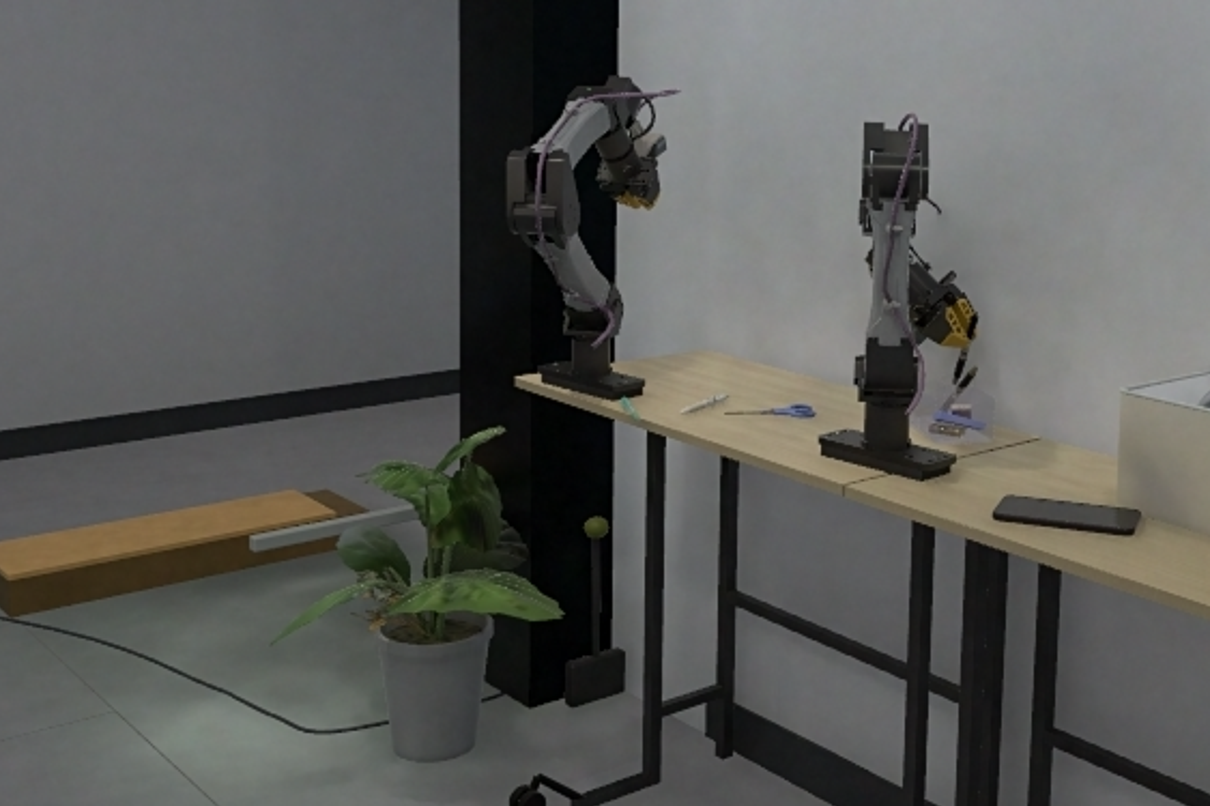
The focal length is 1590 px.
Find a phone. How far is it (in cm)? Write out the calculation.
Pixel: (1028, 506)
Edge pixels: (997, 506), (1139, 523)
Size in pixels = sqrt((1139 - 997)^2 + (523 - 506)^2) = 143 px
Physical size: about 17.3 cm
Depth = focal length * physical size / size in pixels = 1590 * 17.3 / 143 = 192.4 cm
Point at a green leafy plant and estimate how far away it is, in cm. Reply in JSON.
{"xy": [420, 656], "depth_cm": 281.2}
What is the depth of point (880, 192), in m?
2.154
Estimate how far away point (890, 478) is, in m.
2.116
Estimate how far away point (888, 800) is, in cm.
264.8
